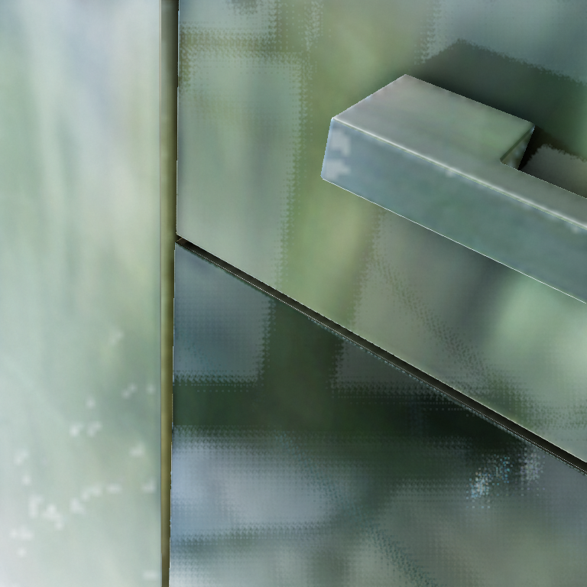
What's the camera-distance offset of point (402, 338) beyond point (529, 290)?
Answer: Around 3.0 cm, I think.
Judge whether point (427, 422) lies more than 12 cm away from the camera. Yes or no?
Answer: Yes
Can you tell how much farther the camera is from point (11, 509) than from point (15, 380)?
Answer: I'd say 13.3 cm.
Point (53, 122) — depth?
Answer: 21.6 cm or so.
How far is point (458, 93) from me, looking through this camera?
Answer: Point (458, 93) sits about 13.6 cm away.
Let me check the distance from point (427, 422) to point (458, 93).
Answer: Approximately 9.6 cm.
